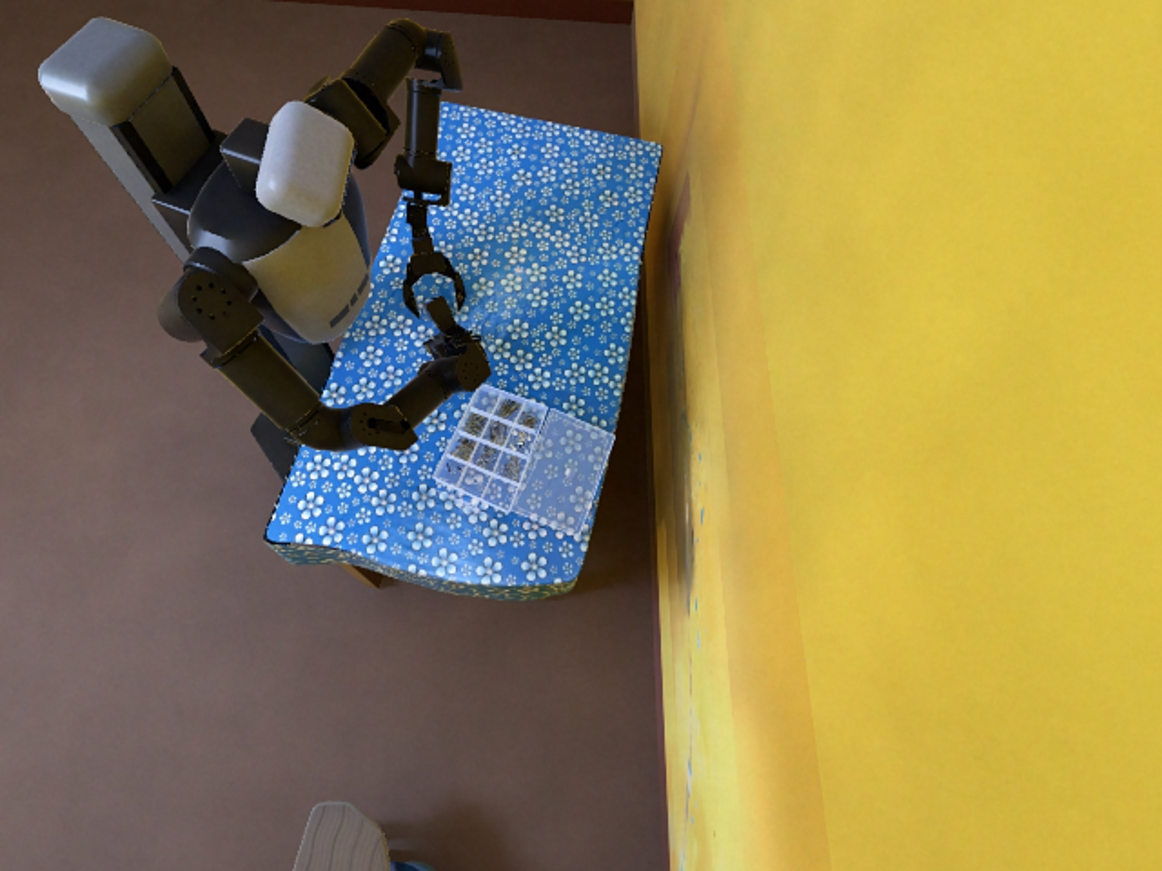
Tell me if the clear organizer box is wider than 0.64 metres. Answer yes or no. No
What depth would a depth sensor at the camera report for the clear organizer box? Around 1.5 metres
